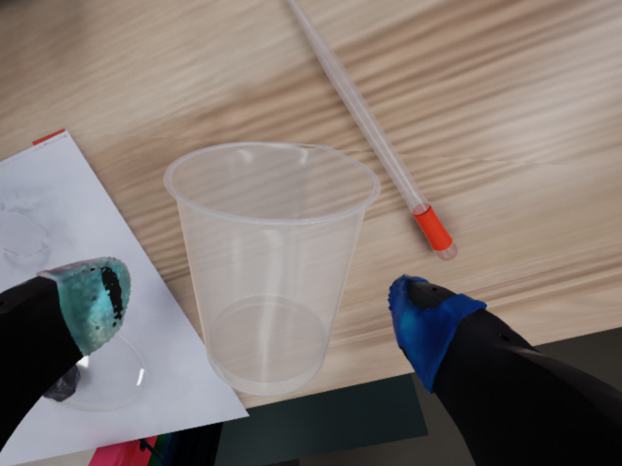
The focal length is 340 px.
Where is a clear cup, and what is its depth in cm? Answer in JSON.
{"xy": [288, 210], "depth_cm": 17.2}
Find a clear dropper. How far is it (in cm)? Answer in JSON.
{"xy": [341, 77], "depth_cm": 13.7}
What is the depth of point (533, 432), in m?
0.067
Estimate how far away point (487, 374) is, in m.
0.080
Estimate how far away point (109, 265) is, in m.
0.105
